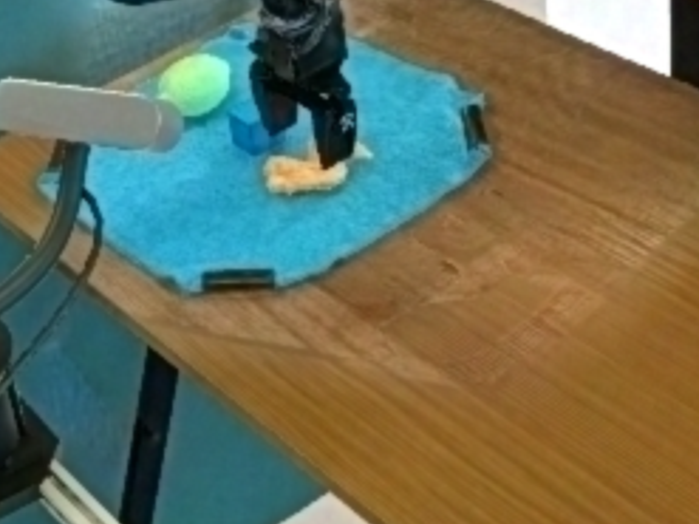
Q: Which lies at the greater depth: the spot at (510, 41) or the spot at (660, 392)?
(a) the spot at (660, 392)
(b) the spot at (510, 41)
A: b
Q: Distance of the spot at (448, 516) relative to the spot at (499, 168)?
(a) 190 mm
(b) 323 mm
(c) 549 mm
A: b
Q: What's the as-the-crow-flies distance from the spot at (660, 392) to the spot at (488, 380)?
(a) 50 mm
(b) 96 mm
(c) 26 mm
(d) 183 mm
A: b
